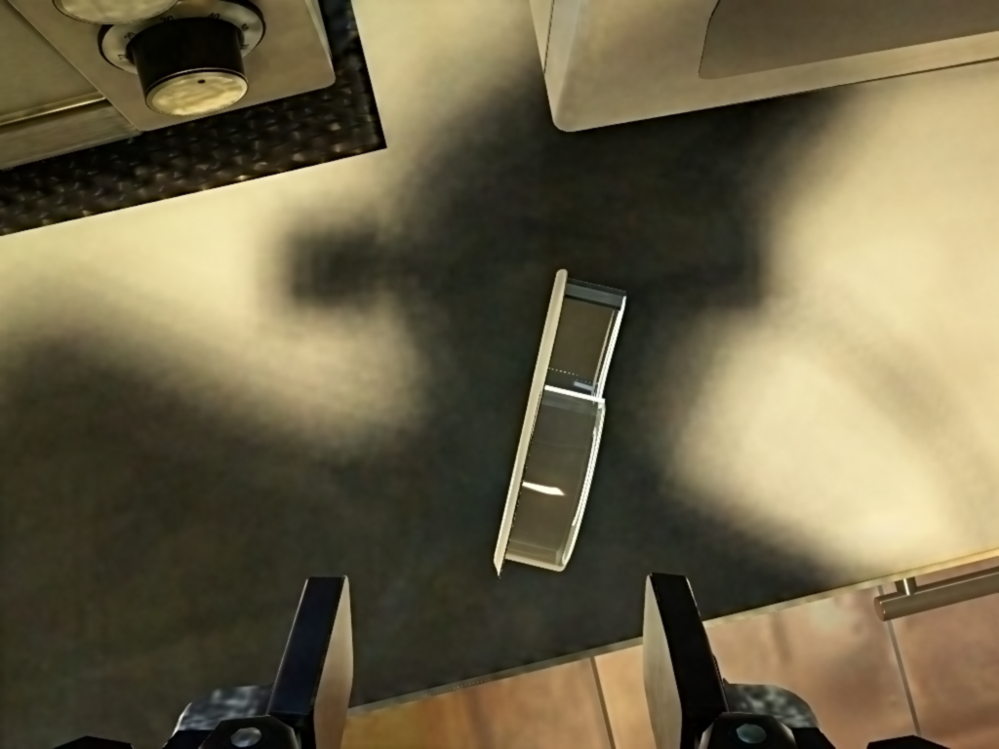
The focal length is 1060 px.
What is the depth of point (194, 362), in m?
0.379
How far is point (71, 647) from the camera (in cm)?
36.8
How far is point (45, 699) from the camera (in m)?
0.366
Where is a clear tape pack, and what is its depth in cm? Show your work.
Pixel: (531, 506)
Edge pixels: (532, 564), (594, 283)
Size in the image = sqrt((594 - 532)^2 + (564 - 283)^2) = 288 px
Actual size ≈ 9.4 cm
Depth = focal length * actual size / size in the image = 1060 * 9.4 / 288 = 34.6 cm
